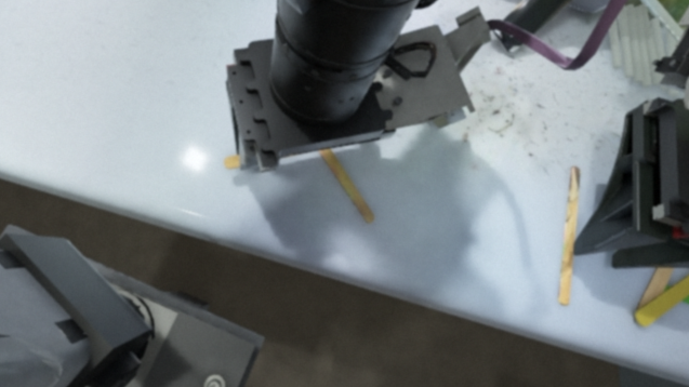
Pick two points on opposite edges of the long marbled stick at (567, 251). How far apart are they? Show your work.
True size ≈ 13.4 cm
Edges: (563, 304), (575, 165)
Size in the image = √((575 - 563)² + (304 - 165)²) = 140 px
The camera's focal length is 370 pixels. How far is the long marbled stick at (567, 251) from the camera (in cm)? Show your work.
Distance from the camera = focal length · true size / size in the image = 370 · 13.4 / 140 = 35.4 cm
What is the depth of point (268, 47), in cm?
22.8
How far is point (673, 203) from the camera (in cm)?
23.0
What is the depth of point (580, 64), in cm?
17.6
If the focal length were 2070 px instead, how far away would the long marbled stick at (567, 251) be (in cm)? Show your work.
Distance from the camera = focal length · true size / size in the image = 2070 · 13.4 / 140 = 198.1 cm
